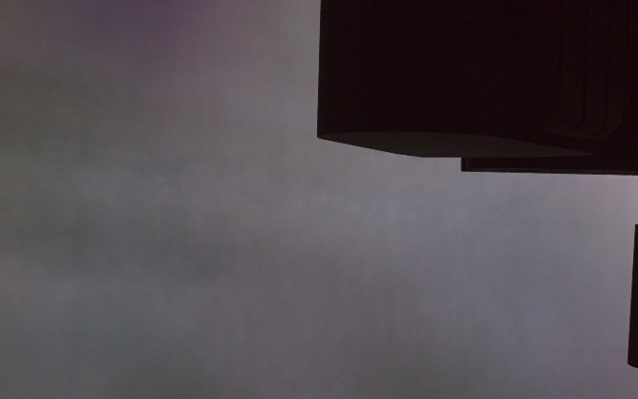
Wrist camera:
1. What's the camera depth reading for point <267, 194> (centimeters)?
About 30.0 centimeters.
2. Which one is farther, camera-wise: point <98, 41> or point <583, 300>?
Point <583, 300>.
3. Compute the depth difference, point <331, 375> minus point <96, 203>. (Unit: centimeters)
About 5.0 centimeters.
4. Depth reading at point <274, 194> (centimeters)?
About 30.1 centimeters.
